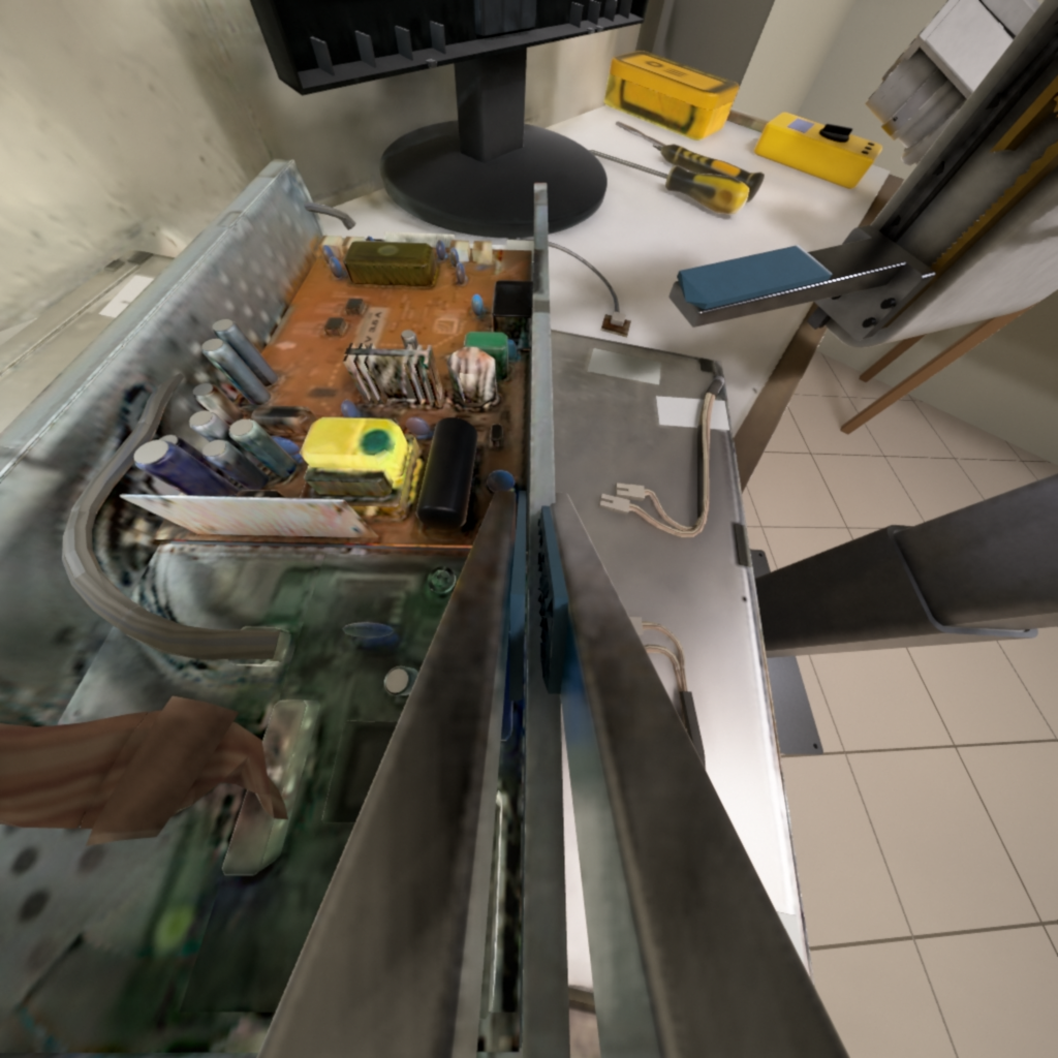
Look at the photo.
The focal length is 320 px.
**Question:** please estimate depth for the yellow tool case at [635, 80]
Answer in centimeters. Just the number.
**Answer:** 39.0

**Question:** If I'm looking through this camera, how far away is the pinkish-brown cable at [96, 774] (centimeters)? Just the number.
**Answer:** 5.7

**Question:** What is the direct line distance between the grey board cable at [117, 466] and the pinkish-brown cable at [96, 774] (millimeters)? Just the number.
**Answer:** 80

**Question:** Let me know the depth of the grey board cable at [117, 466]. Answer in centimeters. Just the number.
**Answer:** 9.0

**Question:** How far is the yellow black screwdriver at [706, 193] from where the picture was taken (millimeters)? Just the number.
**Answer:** 304

